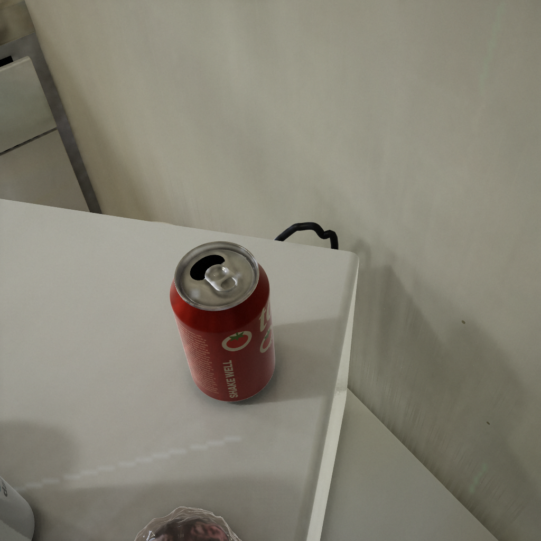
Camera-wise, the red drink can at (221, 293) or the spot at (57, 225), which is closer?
the red drink can at (221, 293)
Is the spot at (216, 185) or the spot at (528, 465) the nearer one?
the spot at (528, 465)
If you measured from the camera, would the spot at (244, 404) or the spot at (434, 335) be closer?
the spot at (244, 404)
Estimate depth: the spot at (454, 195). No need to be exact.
0.47 m
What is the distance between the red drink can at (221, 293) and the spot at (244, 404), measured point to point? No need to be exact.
0.12 m
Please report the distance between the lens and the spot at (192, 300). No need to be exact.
0.40 m
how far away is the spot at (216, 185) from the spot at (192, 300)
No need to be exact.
0.45 m
